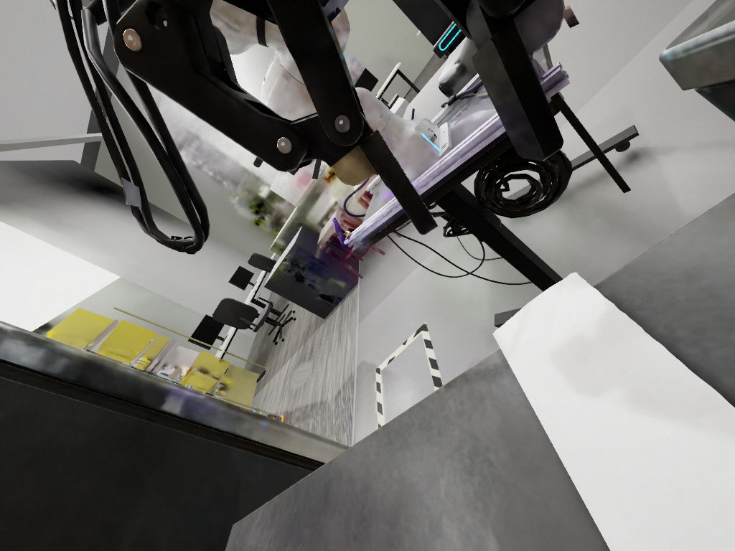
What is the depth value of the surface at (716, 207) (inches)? Depth: 6.1 in.
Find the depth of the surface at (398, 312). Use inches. 81.5 in.
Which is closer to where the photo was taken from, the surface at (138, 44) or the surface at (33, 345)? The surface at (138, 44) is nearer the lens.
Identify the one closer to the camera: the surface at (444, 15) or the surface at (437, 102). The surface at (444, 15) is nearer.
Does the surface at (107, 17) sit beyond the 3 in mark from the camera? Yep
